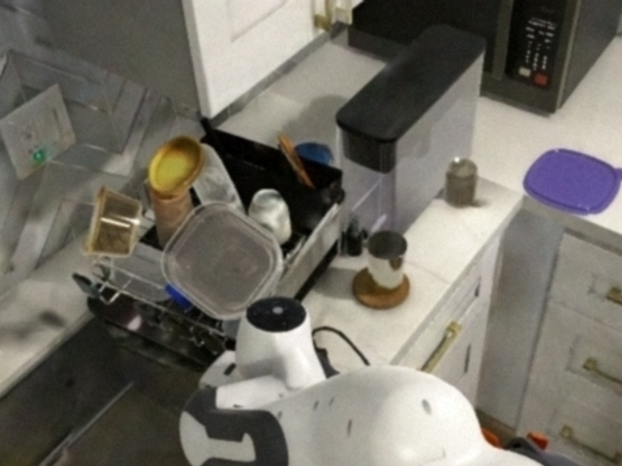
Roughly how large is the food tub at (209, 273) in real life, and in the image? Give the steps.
Actual size ≈ 14.8 cm
Opposite edges: (190, 300), (251, 219)
Size in pixels = √((251 − 190)² + (300 − 219)²) = 101 px
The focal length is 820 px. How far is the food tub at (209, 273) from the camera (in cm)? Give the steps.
Depth = focal length × actual size / size in pixels = 820 × 14.8 / 101 = 120.2 cm
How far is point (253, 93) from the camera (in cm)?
181.1
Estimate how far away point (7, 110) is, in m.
1.29
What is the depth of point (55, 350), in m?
1.38
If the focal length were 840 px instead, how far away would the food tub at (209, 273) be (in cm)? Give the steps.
Depth = focal length × actual size / size in pixels = 840 × 14.8 / 101 = 123.1 cm
